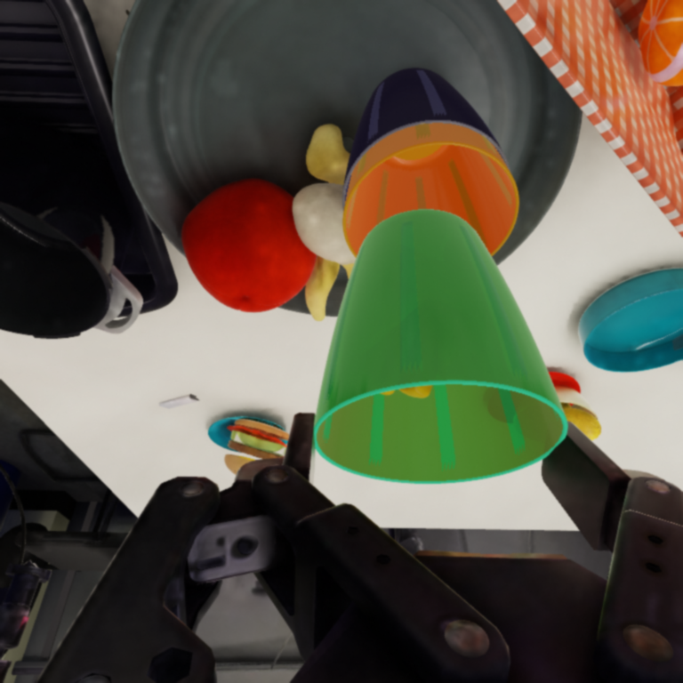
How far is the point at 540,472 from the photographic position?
70.7 centimetres

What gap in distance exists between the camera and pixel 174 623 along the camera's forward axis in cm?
7.4

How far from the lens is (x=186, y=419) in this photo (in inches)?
23.19

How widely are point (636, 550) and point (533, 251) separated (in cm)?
31.7

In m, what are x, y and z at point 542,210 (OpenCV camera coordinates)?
(0.123, -0.080, 0.297)

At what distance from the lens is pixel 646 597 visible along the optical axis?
76 millimetres

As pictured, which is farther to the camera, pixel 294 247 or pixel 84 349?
pixel 84 349

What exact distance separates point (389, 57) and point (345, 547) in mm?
254

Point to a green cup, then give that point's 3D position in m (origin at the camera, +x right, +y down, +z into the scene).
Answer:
(429,261), at (0.028, -0.025, 0.154)

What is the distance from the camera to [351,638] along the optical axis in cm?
7.6

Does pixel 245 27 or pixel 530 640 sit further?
pixel 245 27

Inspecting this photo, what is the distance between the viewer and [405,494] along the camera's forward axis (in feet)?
2.561

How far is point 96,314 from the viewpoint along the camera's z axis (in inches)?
12.50

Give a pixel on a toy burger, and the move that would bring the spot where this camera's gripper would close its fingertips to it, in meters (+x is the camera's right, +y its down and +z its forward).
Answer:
[245, 437], offset (-0.135, 0.077, 0.372)

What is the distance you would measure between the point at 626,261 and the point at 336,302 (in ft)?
0.745

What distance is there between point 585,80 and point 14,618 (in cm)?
64.2

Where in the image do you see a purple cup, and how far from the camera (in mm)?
(381, 115), 219 mm

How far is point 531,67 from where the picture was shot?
0.844 feet

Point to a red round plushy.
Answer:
[251, 269]

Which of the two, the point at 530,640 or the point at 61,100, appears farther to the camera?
the point at 61,100

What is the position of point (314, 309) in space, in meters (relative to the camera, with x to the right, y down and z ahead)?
(-0.018, -0.022, 0.332)
